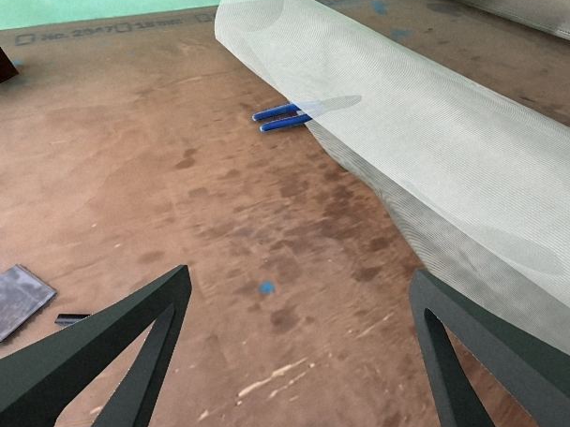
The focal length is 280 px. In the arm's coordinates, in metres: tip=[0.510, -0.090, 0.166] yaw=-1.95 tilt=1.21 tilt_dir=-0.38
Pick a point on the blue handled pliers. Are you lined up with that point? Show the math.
Blue handled pliers: pixel (270, 126)
Going straight down, the gripper lands at: (293, 369)
Offset right in the picture: about -0.056 m
Offset up in the picture: about 0.351 m
Picture right, in the arm's axes = (cos(yaw), sin(yaw)) = (cos(-1.95), sin(-1.95)) = (-0.370, -0.929)
Picture up, in the arm's axes = (-sin(yaw), cos(yaw)) = (0.929, -0.370)
Move = offset right * picture right + offset up * picture up = -0.056 * (-0.370, -0.929) + 0.351 * (0.929, -0.370) = (0.347, -0.078) m
Target = tip + move = (0.510, -0.090) + (0.347, -0.078) = (0.857, -0.168) m
Distance to move = sqrt(0.347^2 + (-0.078)^2) = 0.356 m
Lined up (within 0.02 m)? 0.356 >= 0.02, so no
